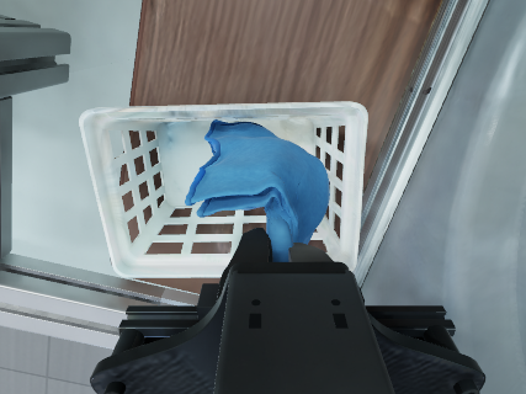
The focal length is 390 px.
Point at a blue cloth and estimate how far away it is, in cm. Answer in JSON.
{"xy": [292, 191], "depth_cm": 17.1}
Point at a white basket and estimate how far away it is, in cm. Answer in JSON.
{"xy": [302, 120], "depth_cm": 26.1}
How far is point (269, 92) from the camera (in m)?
0.256
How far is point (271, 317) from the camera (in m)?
0.074
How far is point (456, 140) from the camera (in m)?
0.196
